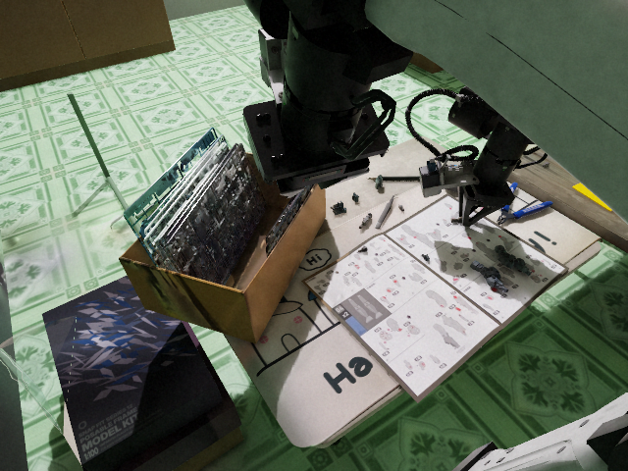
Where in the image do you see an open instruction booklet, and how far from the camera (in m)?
(445, 295), 0.648 m

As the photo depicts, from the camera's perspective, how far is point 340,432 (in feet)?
1.711

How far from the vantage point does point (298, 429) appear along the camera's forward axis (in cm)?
52.5

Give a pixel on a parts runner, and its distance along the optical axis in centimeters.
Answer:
(182, 218), 59.1 centimeters

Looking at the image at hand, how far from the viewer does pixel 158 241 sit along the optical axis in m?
0.574

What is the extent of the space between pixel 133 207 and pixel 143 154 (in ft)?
3.289

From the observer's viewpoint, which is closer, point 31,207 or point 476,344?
point 476,344

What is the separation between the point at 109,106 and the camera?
5.763 feet

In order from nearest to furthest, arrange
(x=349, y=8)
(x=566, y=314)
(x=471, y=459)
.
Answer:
(x=349, y=8) → (x=471, y=459) → (x=566, y=314)

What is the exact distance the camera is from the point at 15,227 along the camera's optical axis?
1.235 meters

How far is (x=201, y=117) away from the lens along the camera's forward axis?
1668 millimetres

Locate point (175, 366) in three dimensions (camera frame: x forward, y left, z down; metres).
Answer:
(0.661, 0.218, 0.206)

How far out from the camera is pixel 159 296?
24.24 inches

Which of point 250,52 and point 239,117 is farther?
point 250,52

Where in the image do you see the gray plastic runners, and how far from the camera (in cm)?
(219,183), 67.4 cm

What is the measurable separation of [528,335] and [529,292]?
329 mm

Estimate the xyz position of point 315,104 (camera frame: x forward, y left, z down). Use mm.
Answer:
(259, -1, -81)

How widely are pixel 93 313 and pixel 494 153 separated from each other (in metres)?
0.722

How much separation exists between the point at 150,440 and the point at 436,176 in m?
0.598

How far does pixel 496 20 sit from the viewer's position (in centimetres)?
13.7
